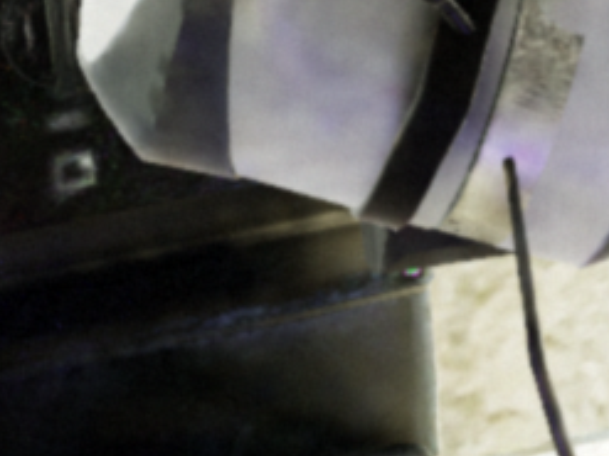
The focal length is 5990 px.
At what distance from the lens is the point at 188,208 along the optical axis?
212.6 centimetres

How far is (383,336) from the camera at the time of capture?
7.278ft

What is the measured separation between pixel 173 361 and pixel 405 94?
524mm

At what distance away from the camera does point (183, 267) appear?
7.098ft

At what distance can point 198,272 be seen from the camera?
216.9 centimetres

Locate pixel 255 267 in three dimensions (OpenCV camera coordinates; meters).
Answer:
(-0.018, 0.014, 2.178)

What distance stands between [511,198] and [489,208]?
0.050 ft

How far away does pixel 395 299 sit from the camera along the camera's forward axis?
2215 millimetres

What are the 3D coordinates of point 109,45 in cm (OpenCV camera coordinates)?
(-5.5, -5.1, 168.6)

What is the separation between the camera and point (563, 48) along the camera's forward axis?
5.521 ft

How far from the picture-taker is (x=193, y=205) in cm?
212.6

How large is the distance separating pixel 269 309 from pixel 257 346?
0.054 feet

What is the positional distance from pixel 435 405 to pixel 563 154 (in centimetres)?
55.9

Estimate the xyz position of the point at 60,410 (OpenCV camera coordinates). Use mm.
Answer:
(-89, 66, 2180)

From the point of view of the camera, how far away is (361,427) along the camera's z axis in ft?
7.31

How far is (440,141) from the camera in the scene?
167.8cm

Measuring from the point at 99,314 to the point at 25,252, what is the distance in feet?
0.22

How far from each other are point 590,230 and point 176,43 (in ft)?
0.44
